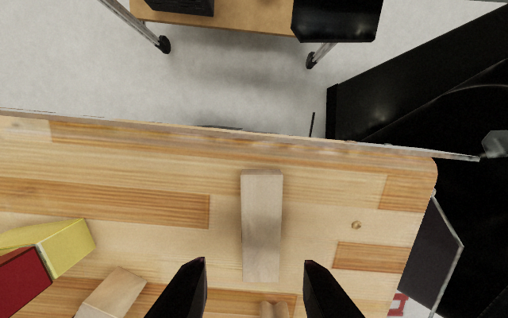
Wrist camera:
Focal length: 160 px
To point the jaws dead-on at the wooden cube @ (117,288), how much should they move horizontally and vertically in the gripper frame, in cm? Reply in plain English.
Slide 11.0 cm left and 4.8 cm down.
What is the depth gap between the gripper fingertips and the wooden rectangular block @ (265,252), along the approach direction only, in cm? Reply in plain English.
Approx. 3.0 cm.
I need to point straight at the point at (372,203). How much left/right, how much up/down, in cm? Reply in plain English.
Move 9.4 cm right and 1.8 cm up.
What's the approach distance from the fingertips to the yellow block @ (64,248), in cm? Reply in plain English.
The yellow block @ (64,248): 2.6 cm.
For the fingertips to meet the point at (421,63), what sideways, vertical and forward/back shift is required, in cm? Reply in plain English.
Go 28.3 cm right, 18.1 cm up and 22.5 cm forward.
How far does the TCP still need to travel forward to reach the level of the wooden cube @ (117,288), in cm? Reply in plain English.
3.0 cm from the fingertips.
